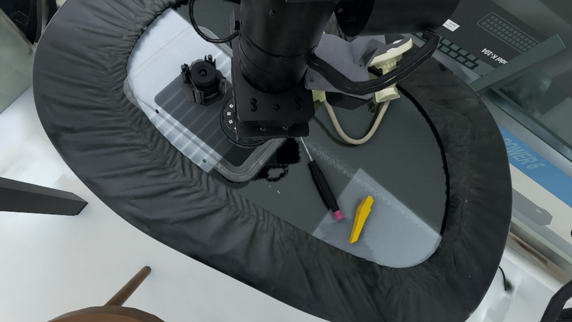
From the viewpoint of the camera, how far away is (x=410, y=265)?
0.398 metres

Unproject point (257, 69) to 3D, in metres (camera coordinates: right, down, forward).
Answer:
(-0.021, -0.067, 0.210)

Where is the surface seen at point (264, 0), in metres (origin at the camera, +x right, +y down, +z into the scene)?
(-0.011, -0.082, 0.147)

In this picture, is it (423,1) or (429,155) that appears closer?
(423,1)

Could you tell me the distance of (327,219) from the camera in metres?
0.388

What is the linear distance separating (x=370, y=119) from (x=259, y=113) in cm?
25.2

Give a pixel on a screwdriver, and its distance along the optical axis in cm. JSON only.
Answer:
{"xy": [320, 178], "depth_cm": 38.6}

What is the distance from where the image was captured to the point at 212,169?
37.1 centimetres

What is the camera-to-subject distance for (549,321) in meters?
0.148

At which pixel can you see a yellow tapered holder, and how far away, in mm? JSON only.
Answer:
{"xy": [360, 212], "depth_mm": 386}

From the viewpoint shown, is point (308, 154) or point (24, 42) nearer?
point (308, 154)

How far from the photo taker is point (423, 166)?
0.437m

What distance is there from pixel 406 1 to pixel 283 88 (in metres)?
0.105

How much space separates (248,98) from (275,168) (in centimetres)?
16.5

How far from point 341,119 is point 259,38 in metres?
0.267

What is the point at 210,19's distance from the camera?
1.365 ft

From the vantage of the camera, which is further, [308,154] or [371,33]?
[308,154]

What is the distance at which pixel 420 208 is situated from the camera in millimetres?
420

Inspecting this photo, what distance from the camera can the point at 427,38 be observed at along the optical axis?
185 millimetres
